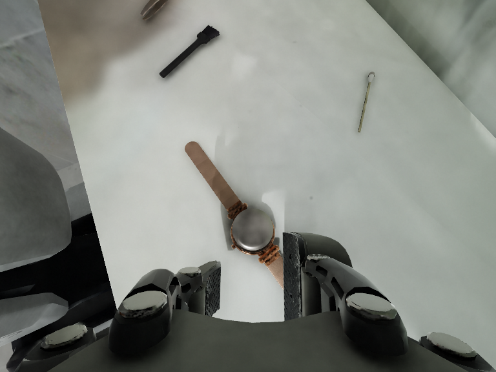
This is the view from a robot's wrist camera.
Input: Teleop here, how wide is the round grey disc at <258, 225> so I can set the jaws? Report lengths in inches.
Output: 1 inch
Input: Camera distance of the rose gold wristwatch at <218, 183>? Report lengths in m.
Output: 0.15 meters
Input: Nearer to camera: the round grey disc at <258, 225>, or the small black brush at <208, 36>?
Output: the round grey disc
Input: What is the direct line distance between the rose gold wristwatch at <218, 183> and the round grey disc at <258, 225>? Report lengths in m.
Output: 0.05 meters
